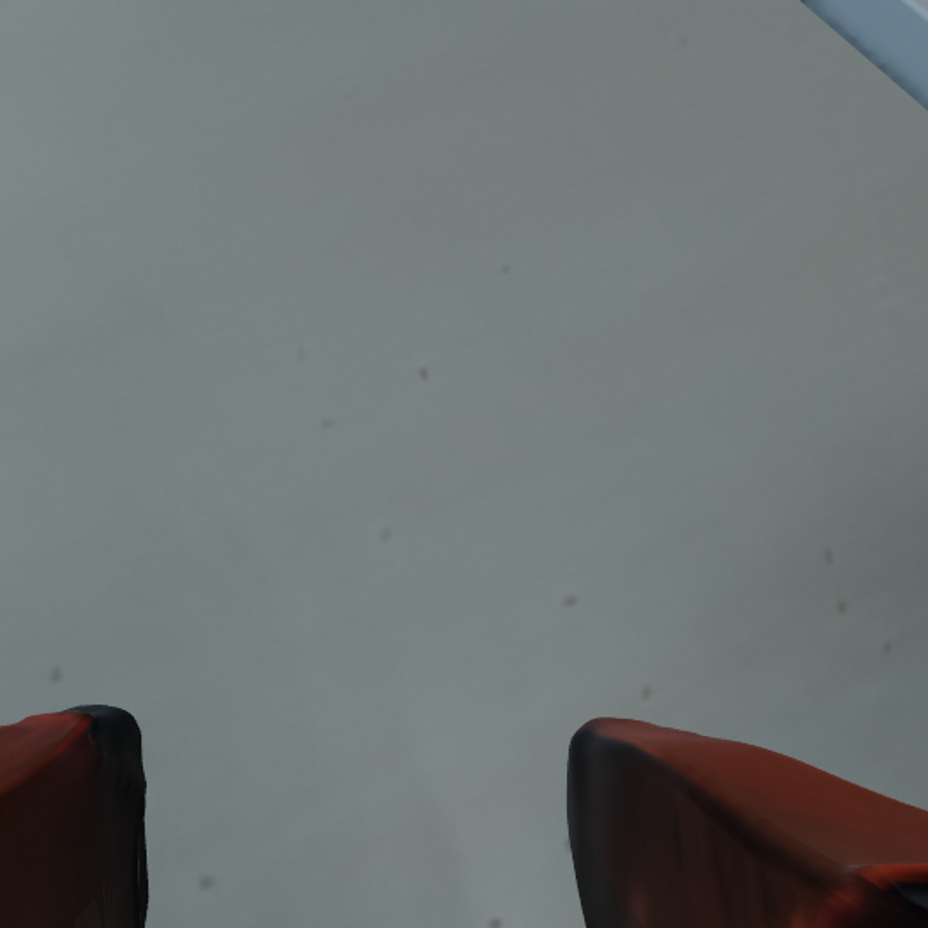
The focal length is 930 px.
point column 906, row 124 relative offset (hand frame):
Right: 16 cm, then up: 12 cm, then forward: 21 cm
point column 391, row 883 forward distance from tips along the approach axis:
9 cm
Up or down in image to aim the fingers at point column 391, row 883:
Down
